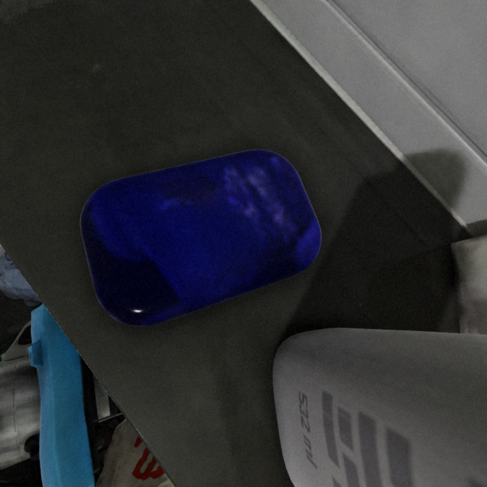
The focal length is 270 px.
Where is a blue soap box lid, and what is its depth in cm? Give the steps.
Location: (181, 225)
Opposite edges: (88, 264), (312, 208)
Size in pixels = √((312 − 88)² + (264 − 208)²) = 231 px
True size ≈ 10.5 cm
Distance from the camera = focal length × true size ÷ size in pixels = 270 × 10.5 ÷ 231 = 12.3 cm
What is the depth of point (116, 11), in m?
0.170
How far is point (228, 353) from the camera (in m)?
0.129
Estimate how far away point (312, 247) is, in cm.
13.0
